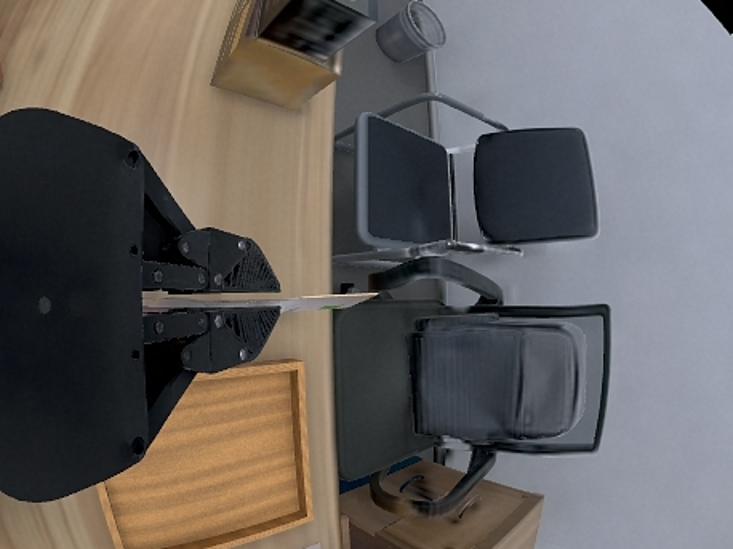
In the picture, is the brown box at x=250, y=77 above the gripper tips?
yes
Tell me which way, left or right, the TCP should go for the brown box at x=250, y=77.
left
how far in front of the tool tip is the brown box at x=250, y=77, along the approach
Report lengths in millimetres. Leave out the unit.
97
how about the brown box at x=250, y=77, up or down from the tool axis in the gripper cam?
up
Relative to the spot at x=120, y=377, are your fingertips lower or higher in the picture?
higher
